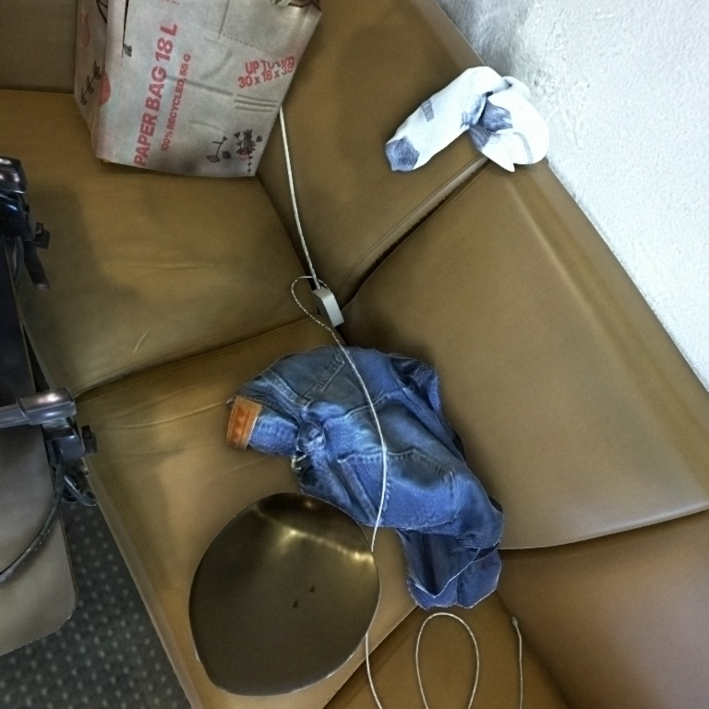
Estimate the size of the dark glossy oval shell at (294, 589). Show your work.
Actual span ≈ 26.5 cm
Endpoints: (189, 616), (377, 569)
Apparent span = √((377 − 189)² + (616 − 569)²) = 194 px
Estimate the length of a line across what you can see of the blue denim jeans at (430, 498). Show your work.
Actual span ≈ 49.0 cm
Endpoints: (357, 346), (480, 600)
Apparent span = √((480 − 357)² + (600 − 346)²) = 282 px
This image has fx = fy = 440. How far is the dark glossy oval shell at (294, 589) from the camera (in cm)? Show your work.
Distance = focal length × actual span ÷ apparent span = 440 × 26.5 ÷ 194 = 60.1 cm
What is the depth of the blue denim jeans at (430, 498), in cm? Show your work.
Distance = focal length × actual span ÷ apparent span = 440 × 49.0 ÷ 282 = 76.5 cm
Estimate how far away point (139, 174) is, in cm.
81.2
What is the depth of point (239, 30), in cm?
67.8
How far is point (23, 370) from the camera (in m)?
0.385
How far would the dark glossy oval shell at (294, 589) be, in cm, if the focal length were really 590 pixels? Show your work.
Distance = focal length × actual span ÷ apparent span = 590 × 26.5 ÷ 194 = 80.6 cm
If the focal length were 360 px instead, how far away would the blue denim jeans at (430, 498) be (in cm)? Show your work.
Distance = focal length × actual span ÷ apparent span = 360 × 49.0 ÷ 282 = 62.6 cm
